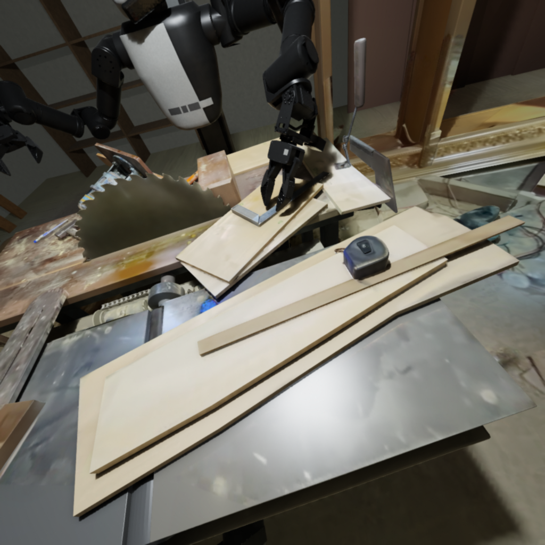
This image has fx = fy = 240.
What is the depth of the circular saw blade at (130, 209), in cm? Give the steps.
Actual size ≈ 38.1 cm
Opposite edges: (79, 226), (200, 186)
Apparent size = sqrt((200 - 79)^2 + (226 - 186)^2) = 127 px
Distance = focal length * actual size / apparent size = 240 * 38.1 / 127 = 72.0 cm
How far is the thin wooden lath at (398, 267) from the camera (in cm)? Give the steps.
Actual size ≈ 71.4 cm
Opposite edges: (198, 348), (518, 219)
Apparent size = sqrt((518 - 198)^2 + (348 - 219)^2) = 345 px
Distance = focal length * actual size / apparent size = 240 * 71.4 / 345 = 49.7 cm
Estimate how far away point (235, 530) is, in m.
0.645
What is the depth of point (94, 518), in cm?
37.4
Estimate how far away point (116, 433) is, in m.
0.405
